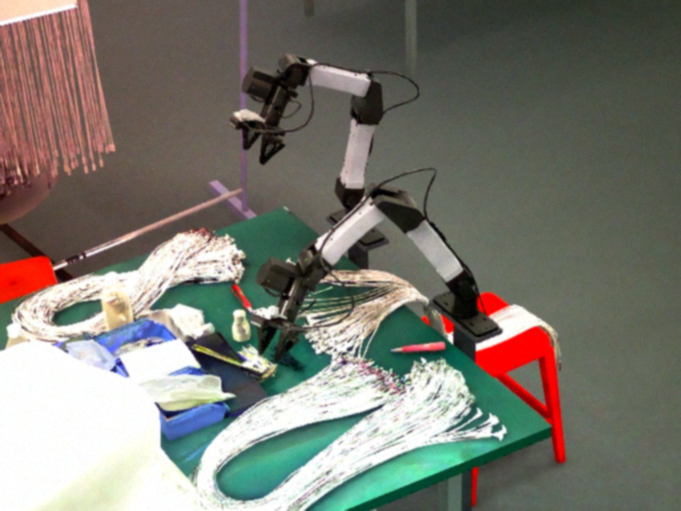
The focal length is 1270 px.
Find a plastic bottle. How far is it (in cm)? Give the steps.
Position in the image: (117, 306)
Edges: (102, 309), (130, 303)
Apparent size = √((130 - 102)² + (309 - 303)²) = 29 px
Physical size ≈ 7.0 cm
Distance from the camera = focal length · physical size / apparent size = 1270 · 7.0 / 29 = 306.6 cm
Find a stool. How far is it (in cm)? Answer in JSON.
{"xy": [488, 361], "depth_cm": 355.3}
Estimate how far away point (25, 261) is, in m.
4.075
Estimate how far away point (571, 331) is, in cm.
442.3
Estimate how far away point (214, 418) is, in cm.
291.7
